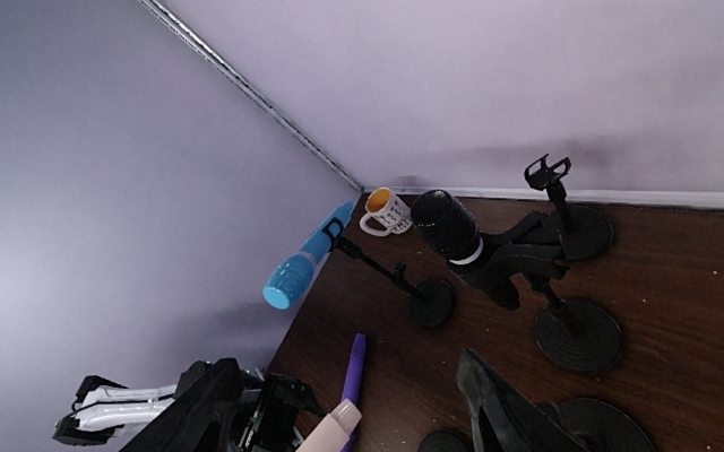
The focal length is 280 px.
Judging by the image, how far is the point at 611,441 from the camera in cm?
35.5

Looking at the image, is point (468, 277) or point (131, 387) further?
point (131, 387)

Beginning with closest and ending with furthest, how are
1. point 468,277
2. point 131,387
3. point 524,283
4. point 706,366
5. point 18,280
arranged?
point 468,277 < point 706,366 < point 524,283 < point 18,280 < point 131,387

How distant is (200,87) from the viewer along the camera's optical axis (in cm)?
74.3

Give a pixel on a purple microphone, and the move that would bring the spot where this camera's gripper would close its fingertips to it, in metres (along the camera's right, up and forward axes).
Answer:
(359, 353), offset (-0.003, -0.255, 0.566)

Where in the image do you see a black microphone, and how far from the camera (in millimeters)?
[458, 240], 219 millimeters

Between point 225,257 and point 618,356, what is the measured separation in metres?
0.892

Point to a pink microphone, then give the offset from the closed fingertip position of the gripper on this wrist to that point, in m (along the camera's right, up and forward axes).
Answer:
[326, 431], offset (-0.032, -0.157, 0.182)

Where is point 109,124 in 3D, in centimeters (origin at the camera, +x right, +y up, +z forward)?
(-58.2, 23.3, 64.0)

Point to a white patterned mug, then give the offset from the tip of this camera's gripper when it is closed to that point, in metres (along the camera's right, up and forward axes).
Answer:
[391,215], offset (0.084, 0.076, 0.652)

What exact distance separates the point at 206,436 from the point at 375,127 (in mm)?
699

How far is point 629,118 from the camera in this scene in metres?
0.390

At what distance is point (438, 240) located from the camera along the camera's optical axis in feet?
0.718

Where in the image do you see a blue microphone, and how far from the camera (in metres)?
(287, 275), 0.325 metres

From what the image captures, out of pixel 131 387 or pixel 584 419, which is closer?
pixel 584 419

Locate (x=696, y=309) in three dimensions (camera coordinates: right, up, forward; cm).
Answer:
(45.5, -11.3, 37.8)

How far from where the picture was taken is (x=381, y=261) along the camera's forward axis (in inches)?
31.60

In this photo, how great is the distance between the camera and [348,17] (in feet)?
1.501

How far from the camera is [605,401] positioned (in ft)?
1.275

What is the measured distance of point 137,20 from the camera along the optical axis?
0.650m

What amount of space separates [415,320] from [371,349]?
144 mm

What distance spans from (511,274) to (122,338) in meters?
0.897
